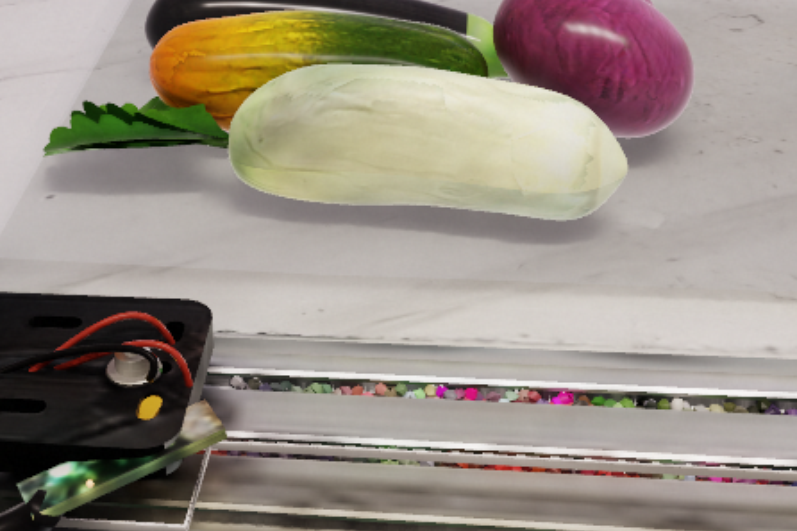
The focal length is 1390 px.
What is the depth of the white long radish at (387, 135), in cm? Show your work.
Actual span ~ 19.6 cm
Endpoints: (71, 112), (623, 153)
Apparent span = sqrt((623 - 71)**2 + (153 - 112)**2) = 554 px
Depth = focal length * actual span / apparent span = 1390 * 19.6 / 554 = 49.2 cm
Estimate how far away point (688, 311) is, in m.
0.429
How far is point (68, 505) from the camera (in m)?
0.342
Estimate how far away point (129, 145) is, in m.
0.502
